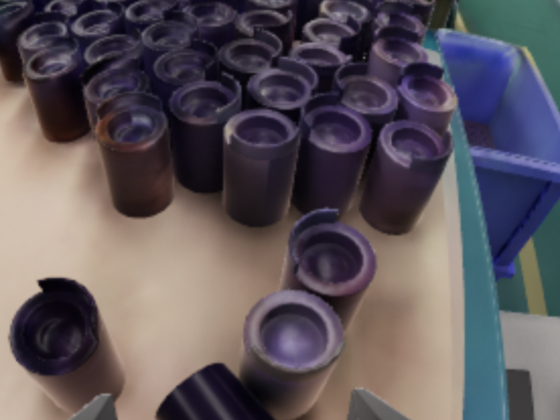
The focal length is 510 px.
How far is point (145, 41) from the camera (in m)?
0.23
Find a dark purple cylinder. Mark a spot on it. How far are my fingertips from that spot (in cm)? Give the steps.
Where the fingertips would meet: at (233, 414), depth: about 11.2 cm
Dark purple cylinder: at (268, 179), depth: about 19.6 cm
Forward = object depth - fingertip depth = 19.6 - 11.2 = 8.4 cm
Right of the fingertips: about 1.7 cm
Down from the fingertips: about -6.7 cm
Distance = sqrt(forward^2 + right^2 + down^2) = sqrt(8.4^2 + 1.7^2 + (-6.7)^2) = 10.9 cm
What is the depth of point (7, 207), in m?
0.23
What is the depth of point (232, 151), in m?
0.19
